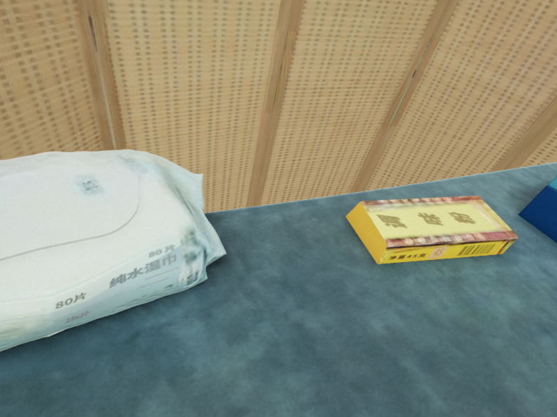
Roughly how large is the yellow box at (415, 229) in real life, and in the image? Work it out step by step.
Real span: about 12.9 cm
Opposite edges: (356, 233), (508, 225)
Apparent span = sqrt((508 - 356)^2 + (233 - 225)^2) = 152 px
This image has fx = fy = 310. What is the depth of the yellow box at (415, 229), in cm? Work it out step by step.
Distance from the camera = focal length * real span / apparent span = 310 * 12.9 / 152 = 26.3 cm
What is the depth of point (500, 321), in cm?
22.0
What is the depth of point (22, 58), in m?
0.527
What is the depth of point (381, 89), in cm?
104.9
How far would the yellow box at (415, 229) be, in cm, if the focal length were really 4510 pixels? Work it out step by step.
Distance from the camera = focal length * real span / apparent span = 4510 * 12.9 / 152 = 382.8 cm
